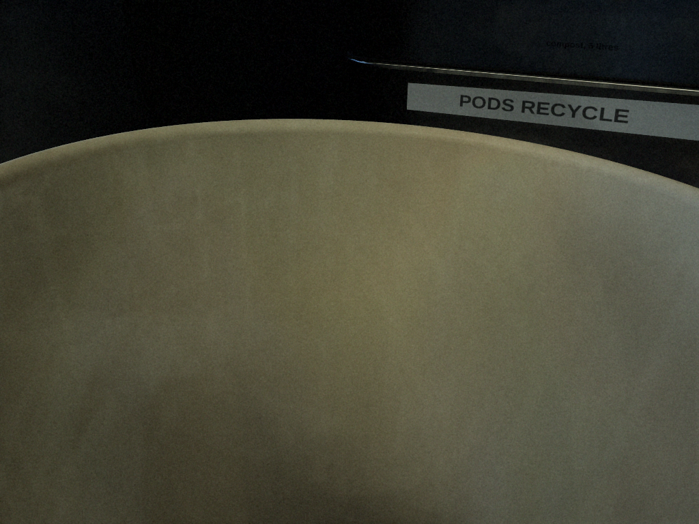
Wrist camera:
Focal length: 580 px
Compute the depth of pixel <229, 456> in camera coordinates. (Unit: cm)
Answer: 10.3 centimetres
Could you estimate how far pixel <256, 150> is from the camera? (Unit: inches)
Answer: 3.5 inches
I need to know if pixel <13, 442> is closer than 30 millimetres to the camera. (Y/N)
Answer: N
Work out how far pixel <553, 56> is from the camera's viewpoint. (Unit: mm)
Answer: 229 millimetres
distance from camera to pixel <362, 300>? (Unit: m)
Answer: 0.102 metres
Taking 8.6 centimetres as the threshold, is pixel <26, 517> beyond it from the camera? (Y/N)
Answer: N
